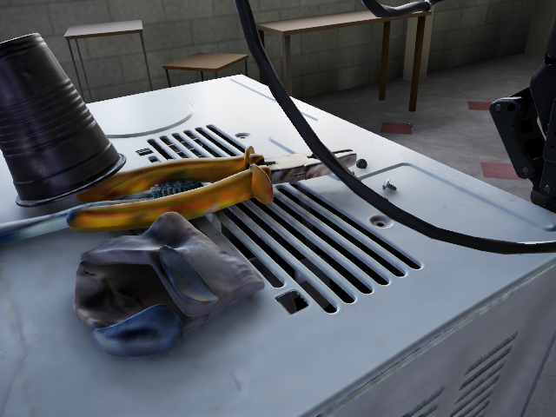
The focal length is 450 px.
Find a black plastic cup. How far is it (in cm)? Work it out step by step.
Pixel: (46, 129)
Endpoints: (28, 34), (75, 195)
Apparent span = sqrt((75 - 28)**2 + (195 - 34)**2) = 168 px
True span ~ 10.1 cm
Depth = focal length * true span / apparent span = 450 * 10.1 / 168 = 27.1 cm
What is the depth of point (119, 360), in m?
0.196
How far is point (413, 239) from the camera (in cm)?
26.8
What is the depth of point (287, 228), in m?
0.560
